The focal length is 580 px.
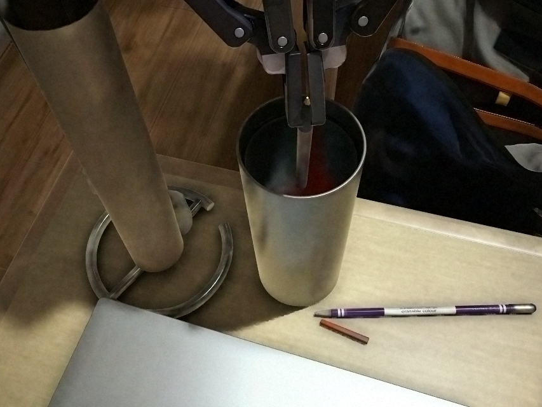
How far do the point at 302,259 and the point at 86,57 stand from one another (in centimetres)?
20.3

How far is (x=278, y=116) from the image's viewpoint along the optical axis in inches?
15.32

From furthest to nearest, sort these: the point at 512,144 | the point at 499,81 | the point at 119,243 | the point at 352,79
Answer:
the point at 352,79
the point at 512,144
the point at 499,81
the point at 119,243

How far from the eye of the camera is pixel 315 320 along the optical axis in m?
0.498

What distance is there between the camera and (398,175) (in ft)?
1.831

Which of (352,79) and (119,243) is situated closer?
(119,243)

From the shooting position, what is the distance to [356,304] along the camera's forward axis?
504 mm

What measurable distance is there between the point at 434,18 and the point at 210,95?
1.077 m

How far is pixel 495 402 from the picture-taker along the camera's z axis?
18.10 inches

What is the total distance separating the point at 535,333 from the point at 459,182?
5.60 inches

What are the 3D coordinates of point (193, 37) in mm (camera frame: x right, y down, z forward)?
(-234, -498, 1750)

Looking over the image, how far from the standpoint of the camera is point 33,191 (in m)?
1.489

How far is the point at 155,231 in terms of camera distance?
45.5 cm

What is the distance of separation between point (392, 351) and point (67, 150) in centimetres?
127.9

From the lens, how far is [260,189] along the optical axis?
0.346 metres

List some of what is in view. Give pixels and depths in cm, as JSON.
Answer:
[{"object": "purple white pen", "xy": [416, 309], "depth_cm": 49.2}, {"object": "tall brown cylinder", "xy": [75, 82], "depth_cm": 29.9}, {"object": "small reddish-brown stick", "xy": [344, 332], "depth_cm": 48.6}, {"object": "curved metal holder", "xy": [229, 247], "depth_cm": 52.5}]

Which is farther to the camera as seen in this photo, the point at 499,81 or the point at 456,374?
the point at 499,81

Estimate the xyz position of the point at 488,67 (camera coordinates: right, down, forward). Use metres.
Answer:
(0.227, -0.142, 0.613)
